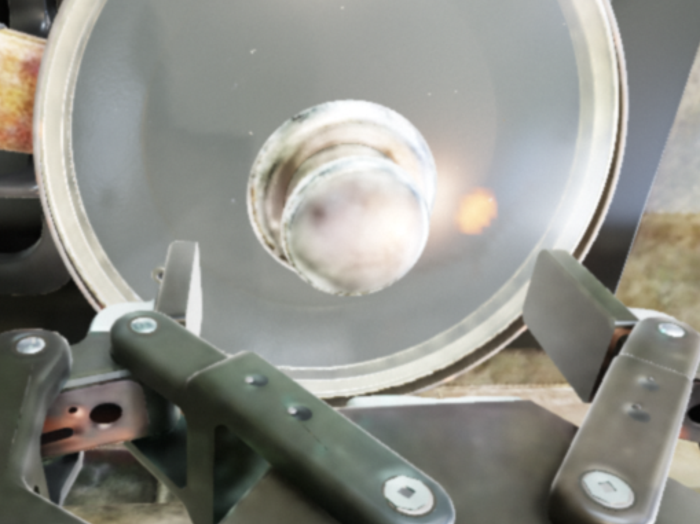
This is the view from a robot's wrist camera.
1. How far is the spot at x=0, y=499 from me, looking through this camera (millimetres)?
71 millimetres from the camera.
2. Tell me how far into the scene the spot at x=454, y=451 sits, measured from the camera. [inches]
Roughly 3.6 inches from the viewpoint.
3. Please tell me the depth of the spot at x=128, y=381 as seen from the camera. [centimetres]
10.6 centimetres or so.
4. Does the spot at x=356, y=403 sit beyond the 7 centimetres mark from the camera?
Yes
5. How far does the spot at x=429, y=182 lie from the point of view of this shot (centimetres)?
About 20.2 centimetres.
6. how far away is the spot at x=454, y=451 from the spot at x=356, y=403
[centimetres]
I'd say 1.7 centimetres.
